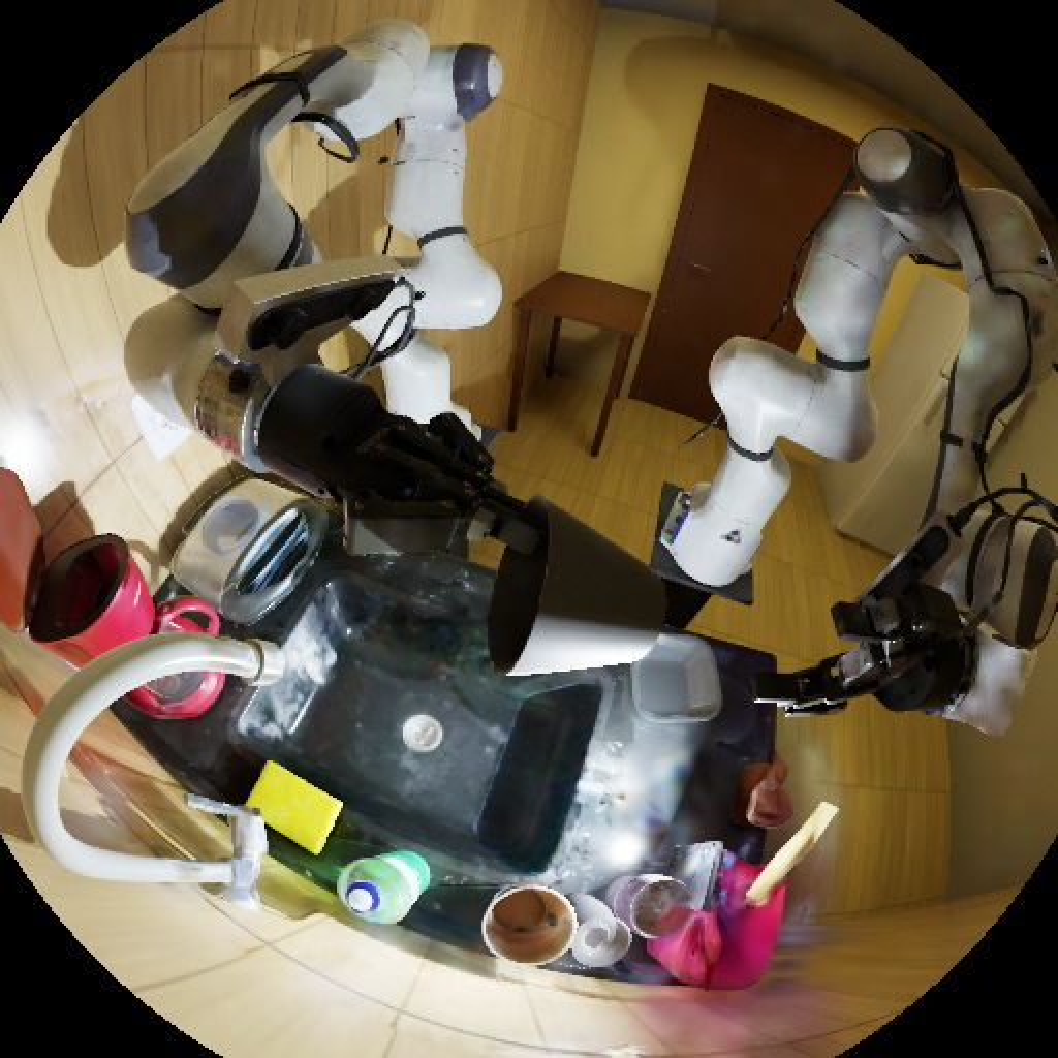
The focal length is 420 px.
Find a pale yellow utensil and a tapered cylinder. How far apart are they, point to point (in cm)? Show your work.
Pale yellow utensil: at (802, 846), depth ≈ 29.2 cm
Tapered cylinder: at (598, 585), depth ≈ 18.5 cm
Offset across the image ≈ 41.0 cm
Depth offset = 29.2 - 18.5 = 10.7 cm
Total distance = sqrt(offset across the image^2 + depth offset^2) = sqrt(41.0^2 + 10.7^2) = 42.4 cm
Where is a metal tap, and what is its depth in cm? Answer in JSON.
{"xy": [182, 651], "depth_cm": 11.0}
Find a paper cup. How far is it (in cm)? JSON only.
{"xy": [517, 928], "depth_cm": 32.1}
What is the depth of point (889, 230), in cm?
25.5
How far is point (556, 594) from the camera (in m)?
0.173
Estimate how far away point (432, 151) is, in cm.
38.8
